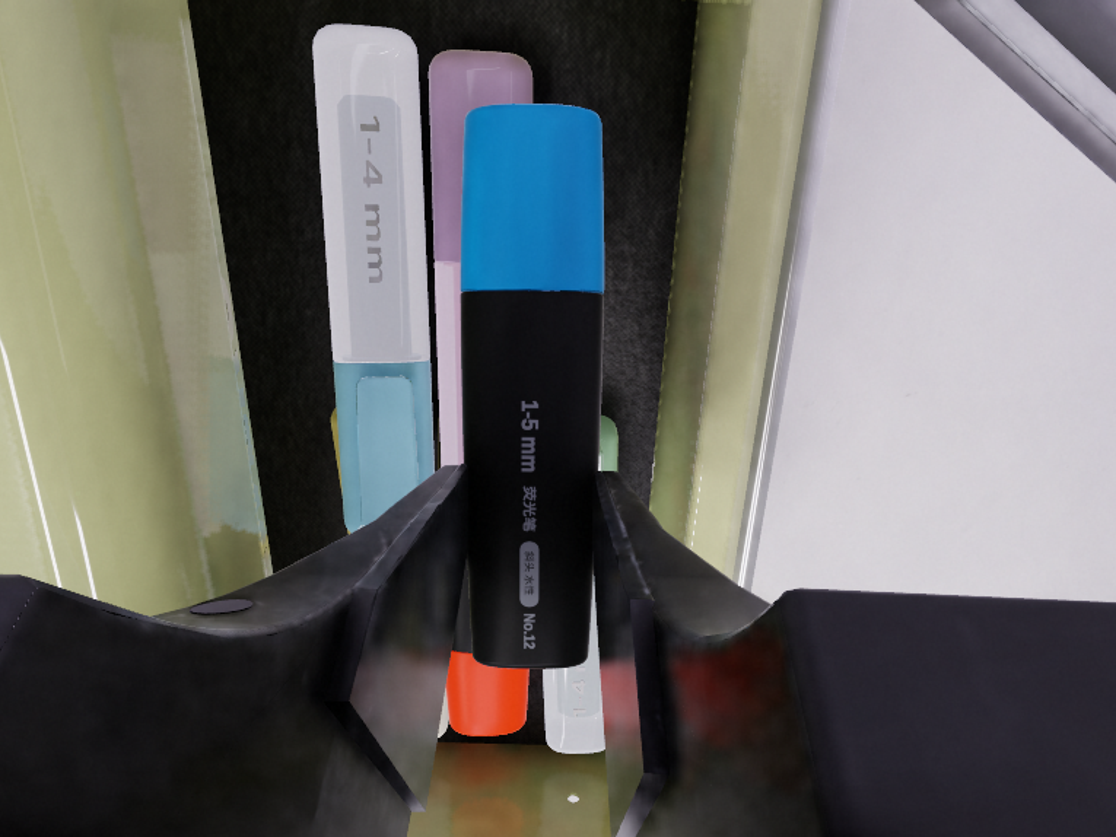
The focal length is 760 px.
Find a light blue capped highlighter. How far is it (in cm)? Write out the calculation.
Position in the image: (346, 59)
Endpoints: (364, 26), (378, 363)
Size in the image = sqrt((378 - 364)^2 + (363 - 26)^2) = 337 px
Physical size: about 7.2 cm
Distance = focal length * physical size / size in the image = 760 * 7.2 / 337 = 16.2 cm
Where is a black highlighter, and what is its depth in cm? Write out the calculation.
Position in the image: (505, 406)
Endpoints: (531, 290), (531, 669)
Size in the image = 669 - 290 = 379 px
Physical size: about 7.3 cm
Distance = focal length * physical size / size in the image = 760 * 7.3 / 379 = 14.6 cm
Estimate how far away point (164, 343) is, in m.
0.113
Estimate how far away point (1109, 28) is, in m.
0.309
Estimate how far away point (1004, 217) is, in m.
0.277
